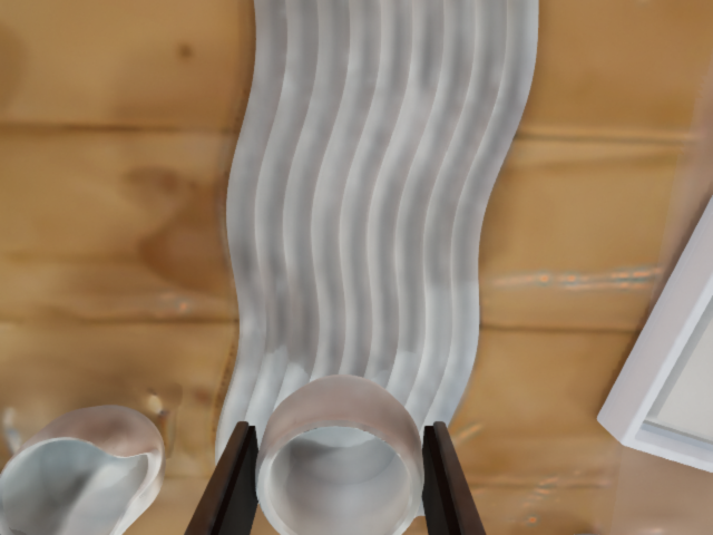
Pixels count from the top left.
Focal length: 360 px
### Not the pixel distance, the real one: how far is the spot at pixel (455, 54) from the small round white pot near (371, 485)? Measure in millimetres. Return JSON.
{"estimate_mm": 179}

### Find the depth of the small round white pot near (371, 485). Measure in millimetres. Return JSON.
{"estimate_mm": 139}

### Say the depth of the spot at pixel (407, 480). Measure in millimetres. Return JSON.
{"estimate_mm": 124}

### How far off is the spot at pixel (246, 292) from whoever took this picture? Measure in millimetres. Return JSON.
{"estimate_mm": 171}

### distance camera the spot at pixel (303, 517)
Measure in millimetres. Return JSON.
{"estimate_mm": 125}

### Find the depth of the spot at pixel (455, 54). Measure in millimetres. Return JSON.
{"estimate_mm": 150}

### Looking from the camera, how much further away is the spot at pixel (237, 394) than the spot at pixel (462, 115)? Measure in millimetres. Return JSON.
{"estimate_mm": 29}

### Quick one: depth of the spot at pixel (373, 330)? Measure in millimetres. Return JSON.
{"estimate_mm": 171}

